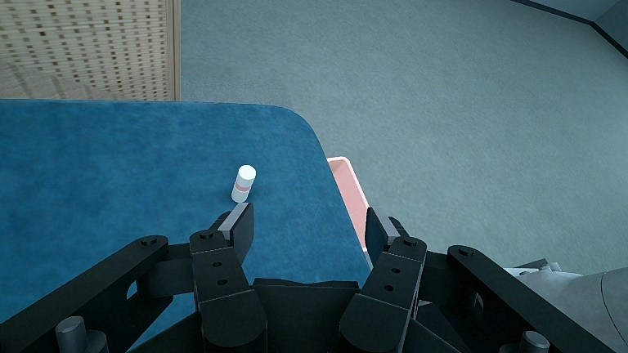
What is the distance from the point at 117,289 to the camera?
82mm

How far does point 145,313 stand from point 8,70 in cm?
99.5

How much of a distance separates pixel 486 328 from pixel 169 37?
1064 millimetres

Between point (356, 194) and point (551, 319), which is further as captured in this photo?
point (356, 194)

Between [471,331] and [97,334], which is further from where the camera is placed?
[471,331]

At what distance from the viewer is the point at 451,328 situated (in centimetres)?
44.6

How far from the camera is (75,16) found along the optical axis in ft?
2.35

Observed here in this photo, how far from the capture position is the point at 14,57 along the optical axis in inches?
27.92

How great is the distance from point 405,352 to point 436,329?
1.629 feet

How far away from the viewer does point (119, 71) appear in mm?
901

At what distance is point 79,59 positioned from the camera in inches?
31.58

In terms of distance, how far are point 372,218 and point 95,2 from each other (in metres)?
0.93

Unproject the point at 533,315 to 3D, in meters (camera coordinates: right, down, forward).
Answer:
(0.055, 0.035, 0.073)

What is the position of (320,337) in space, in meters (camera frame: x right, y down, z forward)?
(0.001, 0.036, 0.065)

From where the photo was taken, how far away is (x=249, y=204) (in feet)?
0.48

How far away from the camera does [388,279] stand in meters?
0.08

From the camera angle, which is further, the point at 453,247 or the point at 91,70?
the point at 91,70
